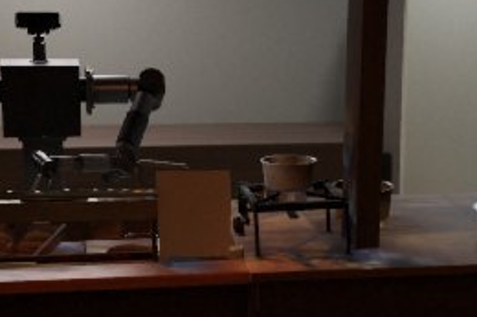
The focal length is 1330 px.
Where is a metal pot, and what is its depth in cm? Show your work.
Location: (285, 180)
Edges: (264, 173), (313, 173)
Size in the image = 313 - 264 = 49 px
Physical size ≈ 15.3 cm
Depth = focal length × physical size / size in the image = 1330 × 15.3 / 49 = 415.3 cm
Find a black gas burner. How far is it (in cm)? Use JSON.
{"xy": [299, 202], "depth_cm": 410.5}
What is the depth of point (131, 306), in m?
3.99
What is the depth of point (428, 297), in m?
4.15
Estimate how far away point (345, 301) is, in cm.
408.8
